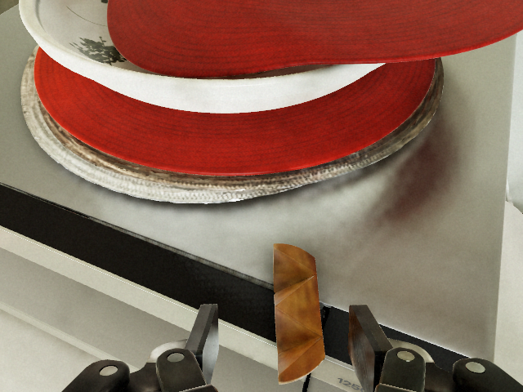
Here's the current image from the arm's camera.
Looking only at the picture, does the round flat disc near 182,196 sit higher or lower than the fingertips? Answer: Higher.
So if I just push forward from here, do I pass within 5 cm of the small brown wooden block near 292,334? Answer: Yes.
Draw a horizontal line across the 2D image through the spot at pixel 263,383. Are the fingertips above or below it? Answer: Above.
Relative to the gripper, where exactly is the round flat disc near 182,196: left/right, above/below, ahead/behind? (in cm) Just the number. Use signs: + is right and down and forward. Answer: (-6, -3, 12)
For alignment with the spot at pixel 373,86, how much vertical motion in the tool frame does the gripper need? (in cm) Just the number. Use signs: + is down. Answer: -11
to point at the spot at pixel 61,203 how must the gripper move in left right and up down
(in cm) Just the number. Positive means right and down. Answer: (-15, -3)
